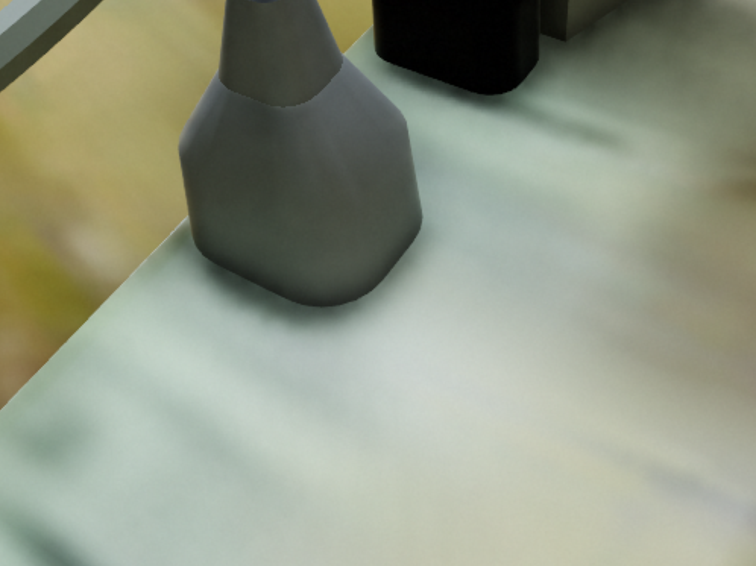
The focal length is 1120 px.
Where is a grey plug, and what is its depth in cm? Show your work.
Pixel: (251, 147)
Edges: (179, 154), (403, 117)
Size in pixels = sqrt((403 - 179)**2 + (154 - 117)**2) = 227 px
Actual size ~ 2.5 cm
Distance = focal length * actual size / size in pixels = 1120 * 2.5 / 227 = 12.3 cm
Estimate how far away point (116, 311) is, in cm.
12.8
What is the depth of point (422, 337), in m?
0.121
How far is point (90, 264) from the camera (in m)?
0.182
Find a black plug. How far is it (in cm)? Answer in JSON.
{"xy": [424, 14], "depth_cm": 14.2}
